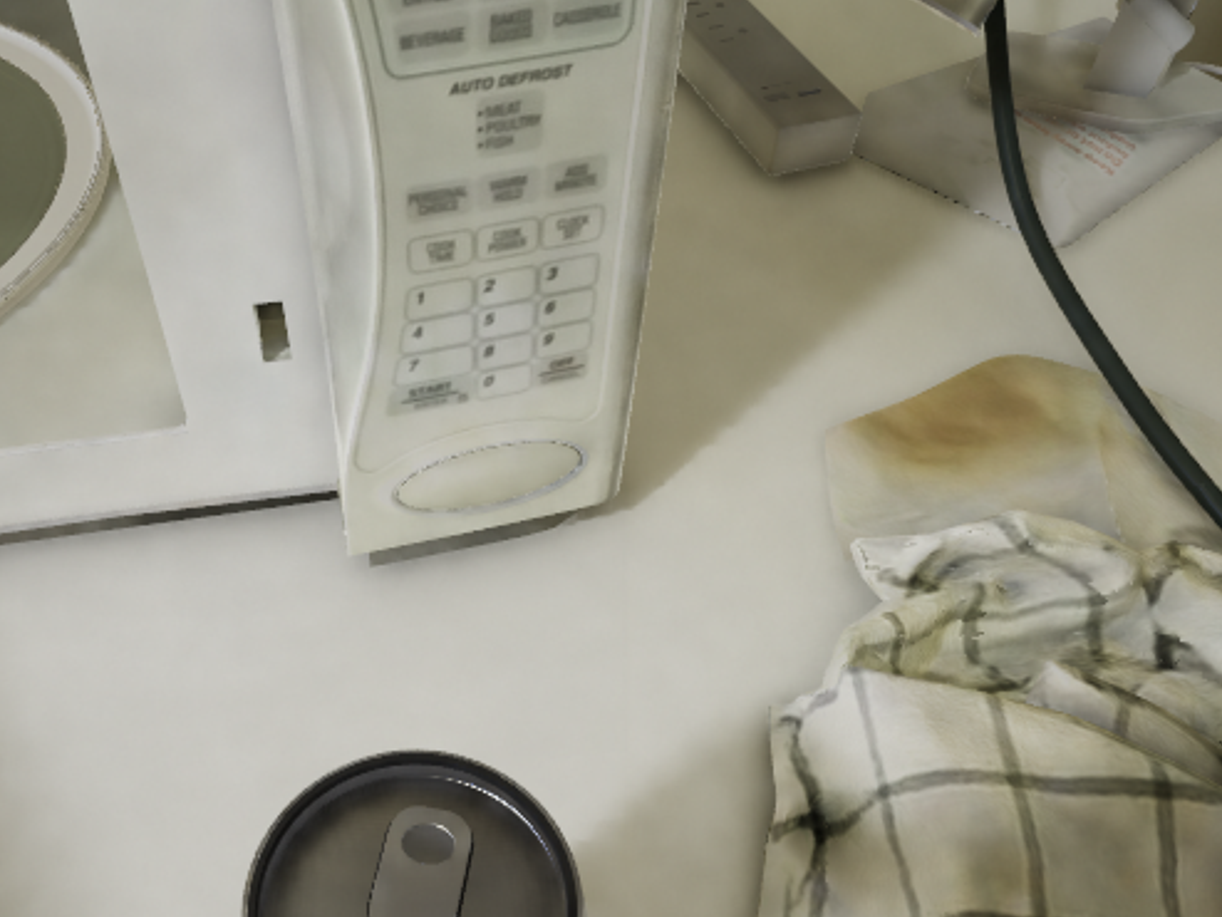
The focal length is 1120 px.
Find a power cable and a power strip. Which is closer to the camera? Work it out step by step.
Power cable: at (1146, 415), depth ≈ 42.3 cm
Power strip: at (782, 107), depth ≈ 54.2 cm
Depths: 42.3 < 54.2
Closer: power cable
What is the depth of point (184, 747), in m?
0.362
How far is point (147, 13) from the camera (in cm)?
27.1
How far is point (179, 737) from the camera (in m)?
0.365
